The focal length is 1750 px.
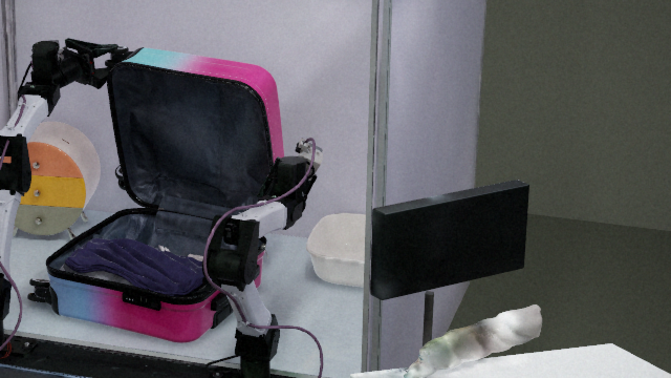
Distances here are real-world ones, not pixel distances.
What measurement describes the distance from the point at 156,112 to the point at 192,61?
227 mm

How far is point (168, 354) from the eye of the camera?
12.609ft

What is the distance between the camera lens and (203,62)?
4055 millimetres

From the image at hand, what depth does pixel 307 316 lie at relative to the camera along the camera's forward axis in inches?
158.73

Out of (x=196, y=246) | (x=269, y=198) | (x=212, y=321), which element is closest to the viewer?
(x=269, y=198)

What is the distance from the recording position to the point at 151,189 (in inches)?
169.55

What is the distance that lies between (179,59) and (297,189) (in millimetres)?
549

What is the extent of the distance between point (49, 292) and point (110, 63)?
1.894ft

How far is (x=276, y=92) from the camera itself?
4.048 metres

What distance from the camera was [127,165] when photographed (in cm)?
426.3

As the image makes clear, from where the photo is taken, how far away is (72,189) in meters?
4.328

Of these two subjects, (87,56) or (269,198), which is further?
(87,56)

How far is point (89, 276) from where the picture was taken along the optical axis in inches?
156.67

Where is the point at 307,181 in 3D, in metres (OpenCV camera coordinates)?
(-0.061, -0.017, 3.825)

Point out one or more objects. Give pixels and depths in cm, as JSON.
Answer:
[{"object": "purple clothing", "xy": [132, 257], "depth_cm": 397.4}]

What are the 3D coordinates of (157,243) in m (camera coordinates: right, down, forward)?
(-0.434, 0.132, 4.274)

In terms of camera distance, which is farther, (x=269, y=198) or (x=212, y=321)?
(x=212, y=321)

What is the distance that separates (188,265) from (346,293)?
0.394m
